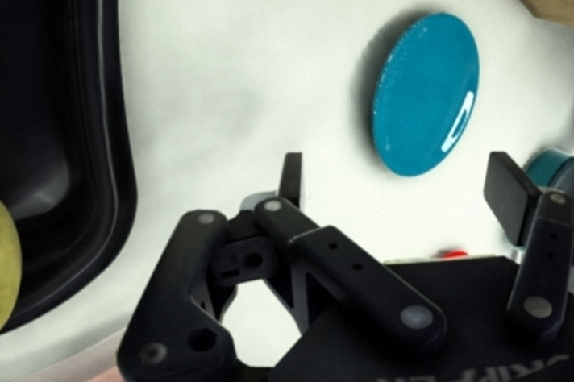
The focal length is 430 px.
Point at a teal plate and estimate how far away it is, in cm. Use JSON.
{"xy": [415, 91], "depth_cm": 23.3}
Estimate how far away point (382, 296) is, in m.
0.080
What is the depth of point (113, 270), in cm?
16.8
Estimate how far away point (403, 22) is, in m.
0.216
